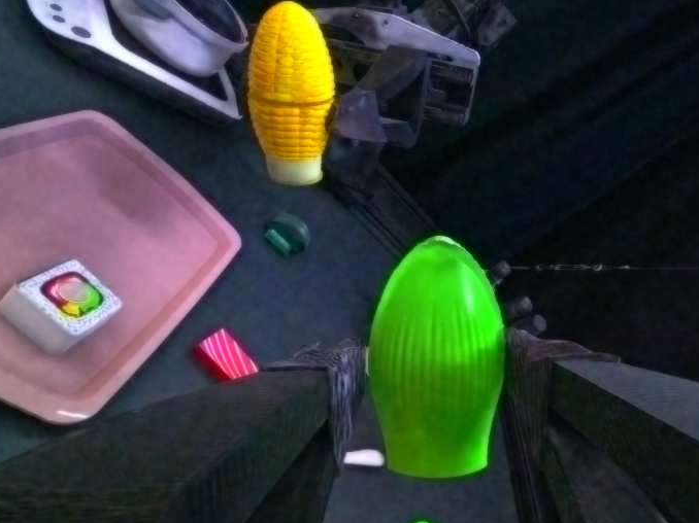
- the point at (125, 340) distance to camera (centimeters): 29.7
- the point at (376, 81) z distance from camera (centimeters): 23.3
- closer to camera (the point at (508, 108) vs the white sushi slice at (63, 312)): white sushi slice at (63, 312)
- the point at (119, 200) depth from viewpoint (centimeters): 36.1
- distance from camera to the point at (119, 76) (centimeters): 42.9
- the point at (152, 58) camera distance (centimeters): 45.0
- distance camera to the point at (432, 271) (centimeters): 10.2
